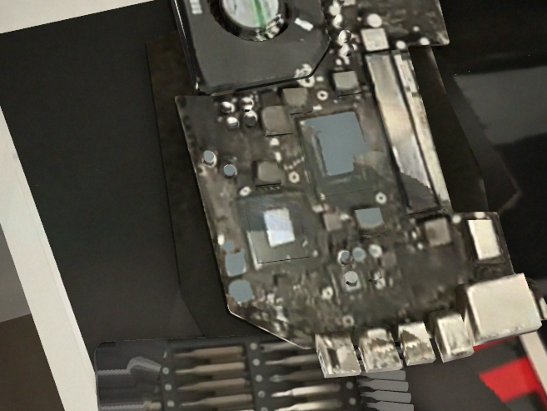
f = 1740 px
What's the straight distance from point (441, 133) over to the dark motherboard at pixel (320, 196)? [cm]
7.0cm
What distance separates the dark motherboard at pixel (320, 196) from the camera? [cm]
72.9cm
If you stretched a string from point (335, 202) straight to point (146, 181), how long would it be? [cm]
7.9cm
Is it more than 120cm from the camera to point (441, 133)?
no
